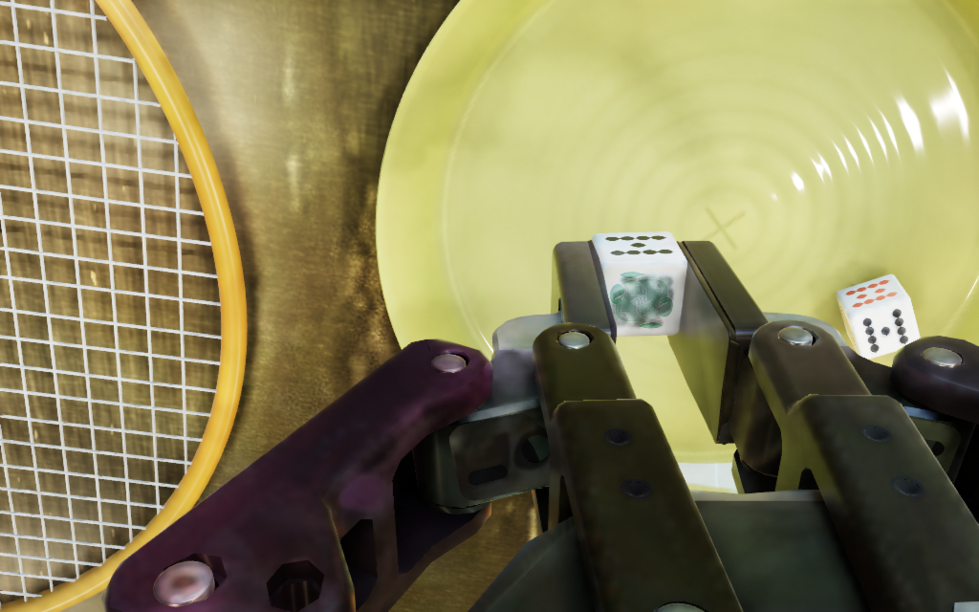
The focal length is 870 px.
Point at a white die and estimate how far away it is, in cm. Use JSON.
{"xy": [877, 309], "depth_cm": 23.3}
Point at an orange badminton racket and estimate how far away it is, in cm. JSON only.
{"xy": [235, 327], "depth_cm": 24.8}
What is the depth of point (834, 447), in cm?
9.5
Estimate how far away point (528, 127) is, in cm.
22.9
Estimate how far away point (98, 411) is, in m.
0.276
